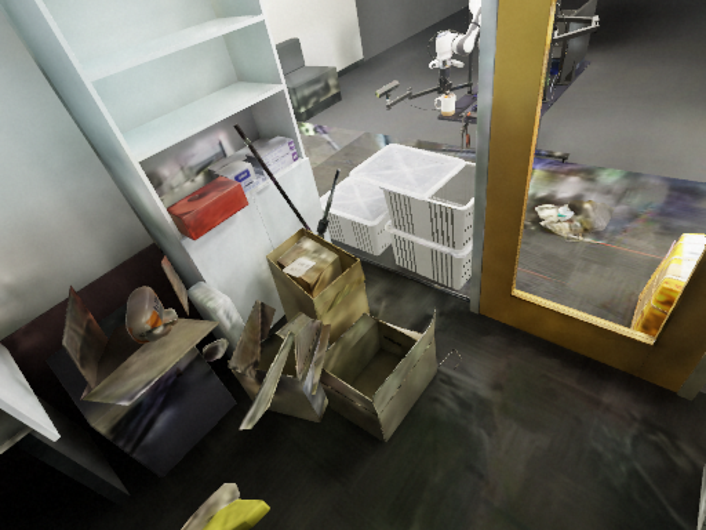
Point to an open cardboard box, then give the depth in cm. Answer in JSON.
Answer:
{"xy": [364, 381], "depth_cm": 198.5}

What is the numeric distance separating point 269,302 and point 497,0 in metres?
1.793

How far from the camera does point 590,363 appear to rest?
6.056 feet

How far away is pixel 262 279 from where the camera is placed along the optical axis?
2183mm

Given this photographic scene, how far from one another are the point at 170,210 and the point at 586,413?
6.734 feet

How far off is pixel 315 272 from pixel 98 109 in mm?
1078

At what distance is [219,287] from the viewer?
6.468 feet

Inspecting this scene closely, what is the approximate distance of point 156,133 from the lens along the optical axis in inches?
65.94

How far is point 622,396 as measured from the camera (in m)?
1.705

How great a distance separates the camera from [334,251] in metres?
1.979

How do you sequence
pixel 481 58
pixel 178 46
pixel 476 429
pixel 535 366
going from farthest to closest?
pixel 535 366, pixel 476 429, pixel 178 46, pixel 481 58

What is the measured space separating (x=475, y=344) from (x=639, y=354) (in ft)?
2.317

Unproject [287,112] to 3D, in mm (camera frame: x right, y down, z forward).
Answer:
(-344, -801, 2003)

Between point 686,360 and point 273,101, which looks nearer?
point 686,360

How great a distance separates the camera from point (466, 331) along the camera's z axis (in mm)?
2108

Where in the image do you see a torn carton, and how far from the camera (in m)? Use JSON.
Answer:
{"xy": [295, 381], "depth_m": 1.632}

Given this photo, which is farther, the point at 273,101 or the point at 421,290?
the point at 421,290

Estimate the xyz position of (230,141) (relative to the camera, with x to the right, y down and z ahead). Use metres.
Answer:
(-0.692, -0.700, 2.162)

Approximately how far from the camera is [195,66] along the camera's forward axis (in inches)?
75.04
